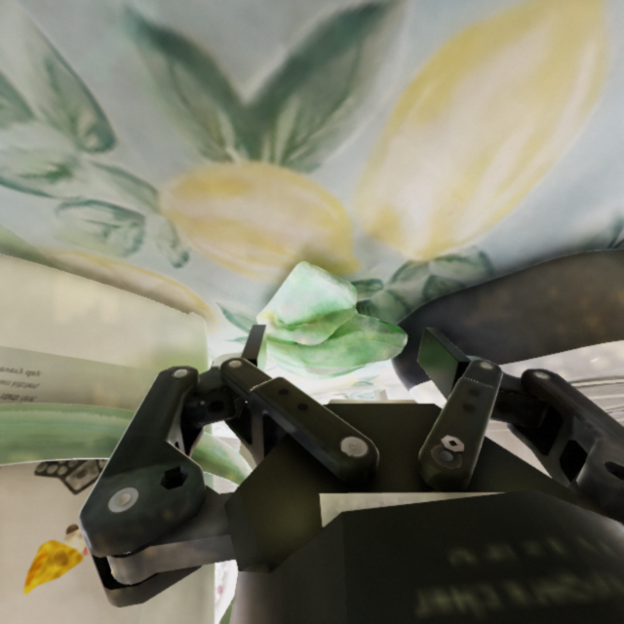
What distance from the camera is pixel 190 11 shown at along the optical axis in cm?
6.7

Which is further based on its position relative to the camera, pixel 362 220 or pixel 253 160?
pixel 362 220

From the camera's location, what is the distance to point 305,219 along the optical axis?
0.12 metres

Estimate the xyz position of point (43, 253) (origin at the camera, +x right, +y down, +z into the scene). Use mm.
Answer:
(-126, -27, 137)

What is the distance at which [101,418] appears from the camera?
0.348 feet

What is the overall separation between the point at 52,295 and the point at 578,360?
9.67 inches

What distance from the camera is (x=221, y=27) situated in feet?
0.23

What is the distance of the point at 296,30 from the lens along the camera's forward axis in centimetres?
7.0

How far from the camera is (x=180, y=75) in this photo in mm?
77

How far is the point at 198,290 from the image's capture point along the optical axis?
6.61 inches

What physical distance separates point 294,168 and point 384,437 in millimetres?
92

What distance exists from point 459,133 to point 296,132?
0.169 feet

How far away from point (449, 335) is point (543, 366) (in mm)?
44

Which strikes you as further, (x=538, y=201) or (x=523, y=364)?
(x=523, y=364)

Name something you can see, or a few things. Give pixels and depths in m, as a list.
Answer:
- green cloth (324,327): 0.169 m

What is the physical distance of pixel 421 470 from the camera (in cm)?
7.1

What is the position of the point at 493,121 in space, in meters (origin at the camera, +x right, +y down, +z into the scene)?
(0.056, -0.059, 0.090)
